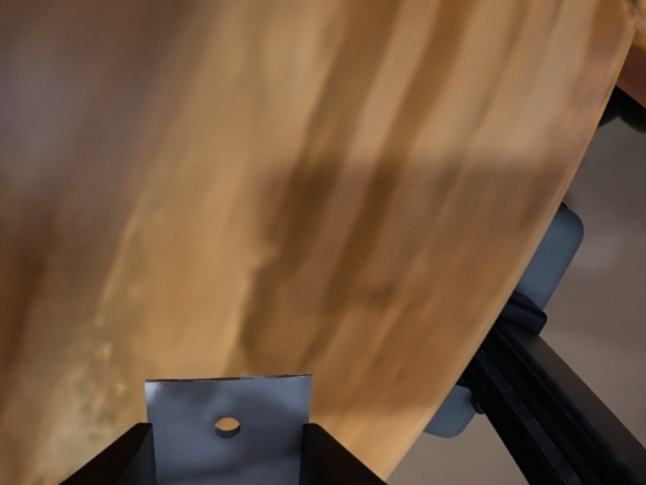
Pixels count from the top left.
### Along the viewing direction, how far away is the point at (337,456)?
3.2 inches

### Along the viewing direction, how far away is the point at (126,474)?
2.8 inches

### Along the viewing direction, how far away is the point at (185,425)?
3.8 inches

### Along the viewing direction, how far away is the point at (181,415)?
3.8 inches

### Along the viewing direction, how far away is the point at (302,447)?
3.9 inches

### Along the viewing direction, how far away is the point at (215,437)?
3.9 inches

